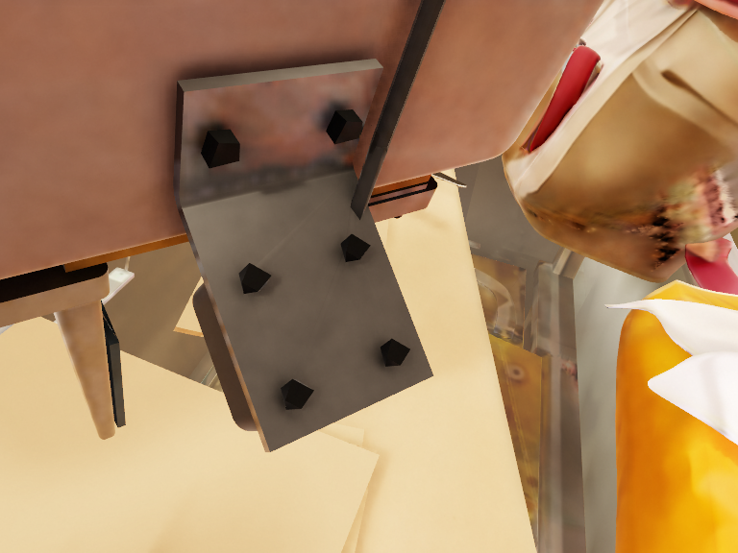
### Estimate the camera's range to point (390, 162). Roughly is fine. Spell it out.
ten centimetres

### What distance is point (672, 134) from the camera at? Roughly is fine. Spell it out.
thirty-nine centimetres

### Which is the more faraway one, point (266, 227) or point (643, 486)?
point (643, 486)

